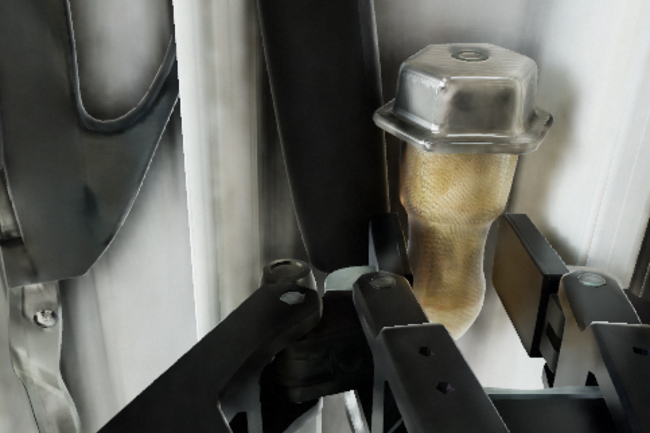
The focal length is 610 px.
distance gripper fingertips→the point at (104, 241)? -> around 3.9 in
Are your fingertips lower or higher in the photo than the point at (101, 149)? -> lower
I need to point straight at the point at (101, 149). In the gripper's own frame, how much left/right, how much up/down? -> left by 3.6 in; up by 1.0 in
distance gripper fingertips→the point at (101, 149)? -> around 3.8 in
